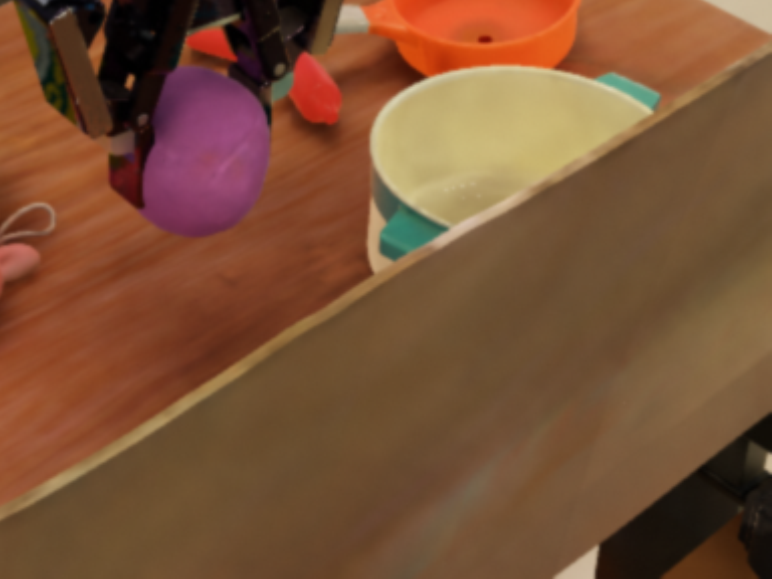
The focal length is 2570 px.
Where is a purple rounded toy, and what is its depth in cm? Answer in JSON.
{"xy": [230, 169], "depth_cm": 95.9}
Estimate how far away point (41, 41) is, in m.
0.91
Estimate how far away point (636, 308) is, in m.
0.95
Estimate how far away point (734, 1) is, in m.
2.72
